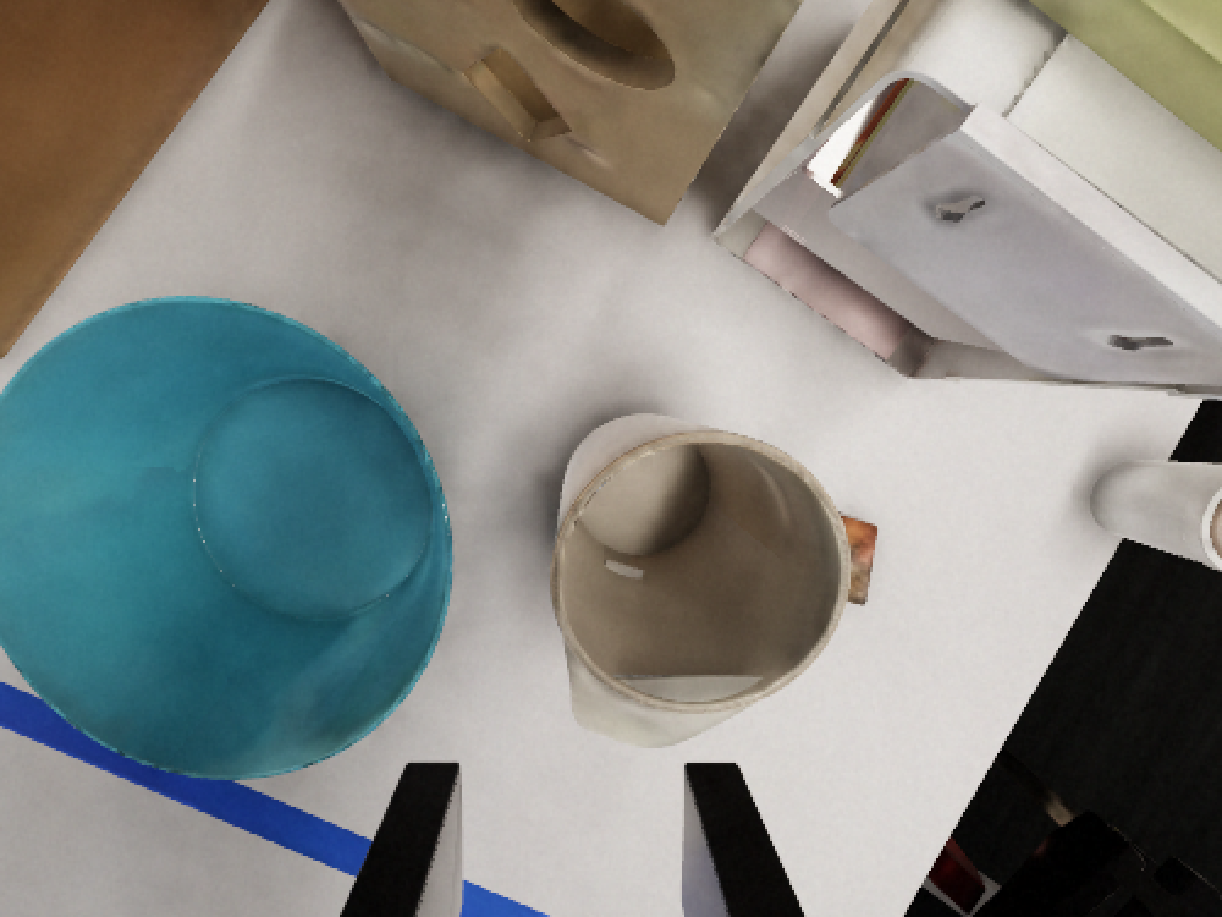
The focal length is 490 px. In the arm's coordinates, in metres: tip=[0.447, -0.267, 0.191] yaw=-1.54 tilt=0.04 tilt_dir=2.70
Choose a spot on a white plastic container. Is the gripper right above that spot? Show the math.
White plastic container: pixel (1154, 277)
Spot straight below the gripper: (576, 499)
Gap right in the picture ≈ 0.109 m
Gap up in the picture ≈ 0.081 m
Picture right, in the arm's axes = (cos(yaw), sin(yaw)) = (cos(-1.54), sin(-1.54)) = (0.031, -1.000)
Picture up, in the arm's axes = (-sin(yaw), cos(yaw)) = (1.000, 0.031)
Move = gap right × picture right + gap up × picture up = 0.109 × (0.031, -1.000) + 0.081 × (1.000, 0.031) = (0.084, -0.106) m
New position = tip + move = (0.447, -0.267) + (0.084, -0.106) = (0.531, -0.373) m
Distance to move = √(0.084² + (-0.106)²) = 0.135 m
Lined up (within 0.02 m)? 0.135 ≥ 0.02, so no
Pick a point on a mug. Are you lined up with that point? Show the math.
Mug: pixel (731, 590)
Spot straight below the gripper: (576, 499)
Gap right in the picture ≈ 0.058 m
Gap up in the picture ≈ -0.019 m
Picture right, in the arm's axes = (cos(yaw), sin(yaw)) = (cos(-1.54), sin(-1.54)) = (0.031, -1.000)
Picture up, in the arm's axes = (-sin(yaw), cos(yaw)) = (1.000, 0.031)
Move = gap right × picture right + gap up × picture up = 0.058 × (0.031, -1.000) + (-0.019) × (1.000, 0.031) = (-0.017, -0.059) m
New position = tip + move = (0.447, -0.267) + (-0.017, -0.059) = (0.430, -0.326) m
Distance to move = √((-0.017)² + (-0.059)²) = 0.061 m
Lined up (within 0.02 m)? 0.061 ≥ 0.02, so no
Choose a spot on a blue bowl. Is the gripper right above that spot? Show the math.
Blue bowl: pixel (287, 580)
Spot straight below the gripper: (576, 499)
Gap right in the picture ≈ -0.142 m
Gap up in the picture ≈ -0.043 m
Picture right, in the arm's axes = (cos(yaw), sin(yaw)) = (cos(-1.54), sin(-1.54)) = (0.031, -1.000)
Picture up, in the arm's axes = (-sin(yaw), cos(yaw)) = (1.000, 0.031)
Move = gap right × picture right + gap up × picture up = -0.142 × (0.031, -1.000) + (-0.043) × (1.000, 0.031) = (-0.047, 0.141) m
New position = tip + move = (0.447, -0.267) + (-0.047, 0.141) = (0.400, -0.126) m
Distance to move = √((-0.047)² + 0.141²) = 0.149 m
Lined up (within 0.02 m)? 0.149 ≥ 0.02, so no
